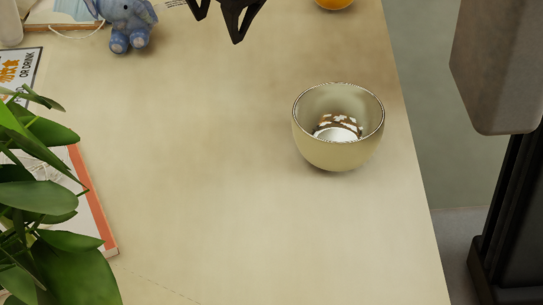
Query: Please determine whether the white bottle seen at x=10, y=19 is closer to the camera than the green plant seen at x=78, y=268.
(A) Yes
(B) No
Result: B
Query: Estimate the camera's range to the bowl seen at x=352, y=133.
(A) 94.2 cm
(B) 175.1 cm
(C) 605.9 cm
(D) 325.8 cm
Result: A
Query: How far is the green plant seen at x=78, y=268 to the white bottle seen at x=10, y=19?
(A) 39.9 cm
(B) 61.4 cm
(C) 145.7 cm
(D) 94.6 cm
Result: B
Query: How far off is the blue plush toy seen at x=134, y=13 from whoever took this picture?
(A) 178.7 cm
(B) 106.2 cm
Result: B
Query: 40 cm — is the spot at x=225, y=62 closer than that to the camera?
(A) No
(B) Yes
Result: A
